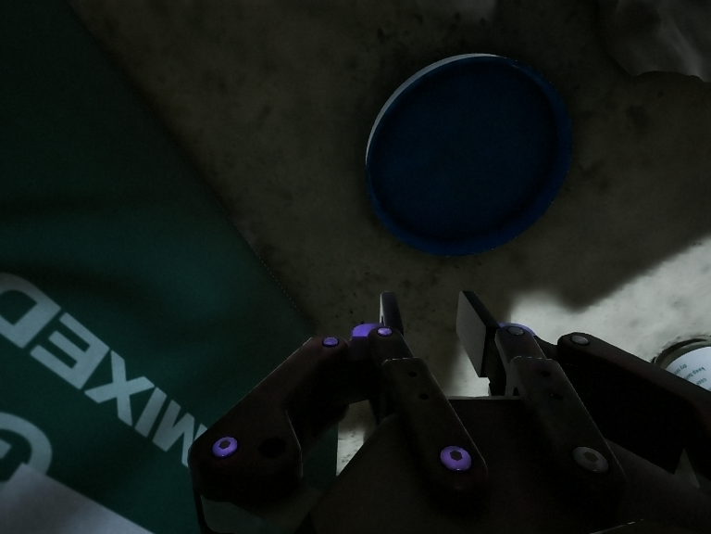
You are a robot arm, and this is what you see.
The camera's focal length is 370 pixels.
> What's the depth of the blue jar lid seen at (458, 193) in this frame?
It's about 7.7 inches away.
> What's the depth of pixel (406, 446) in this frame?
It's about 3.2 inches away.
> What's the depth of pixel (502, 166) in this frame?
It's about 7.3 inches away.
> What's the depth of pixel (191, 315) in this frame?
It's about 6.0 inches away.
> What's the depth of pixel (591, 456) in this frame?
It's about 2.7 inches away.
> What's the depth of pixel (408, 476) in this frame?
It's about 2.9 inches away.
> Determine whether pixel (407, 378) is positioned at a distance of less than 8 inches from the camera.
yep
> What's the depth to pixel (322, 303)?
Maybe 9.6 inches.
